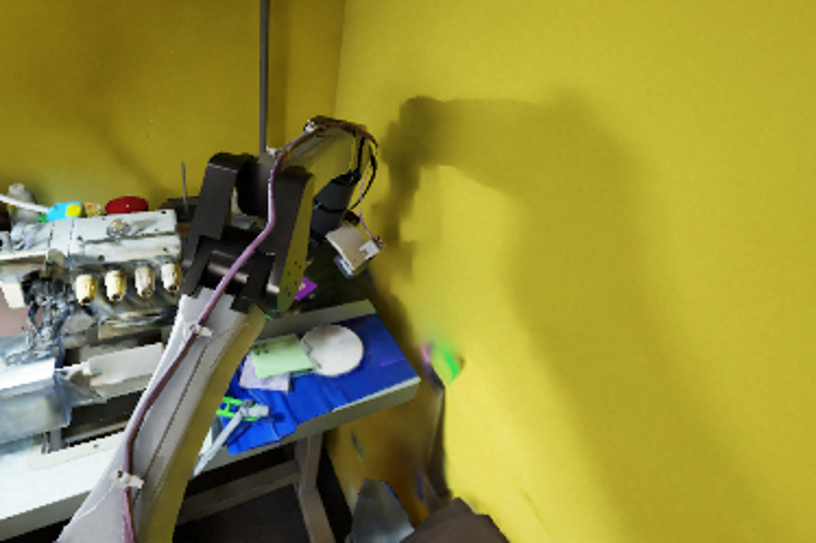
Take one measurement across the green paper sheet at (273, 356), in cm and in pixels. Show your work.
True size ≈ 7.3 cm
Edges: (253, 361), (303, 350)
Apparent size = √((303 - 253)² + (361 - 350)²) = 51 px
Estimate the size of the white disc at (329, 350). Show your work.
True size ≈ 9.1 cm
Edges: (303, 350), (362, 350)
Apparent size = 362 - 303 = 59 px
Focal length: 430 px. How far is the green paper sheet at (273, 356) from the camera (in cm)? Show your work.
Depth = focal length × true size / apparent size = 430 × 7.3 / 51 = 61.5 cm
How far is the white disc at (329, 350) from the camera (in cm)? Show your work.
Depth = focal length × true size / apparent size = 430 × 9.1 / 59 = 66.3 cm
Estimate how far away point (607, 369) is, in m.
0.412
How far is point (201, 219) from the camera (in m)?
0.366
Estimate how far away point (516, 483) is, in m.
0.547
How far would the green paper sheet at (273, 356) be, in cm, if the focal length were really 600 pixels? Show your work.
Depth = focal length × true size / apparent size = 600 × 7.3 / 51 = 85.9 cm
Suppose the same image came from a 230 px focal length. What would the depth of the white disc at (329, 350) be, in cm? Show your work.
Depth = focal length × true size / apparent size = 230 × 9.1 / 59 = 35.5 cm
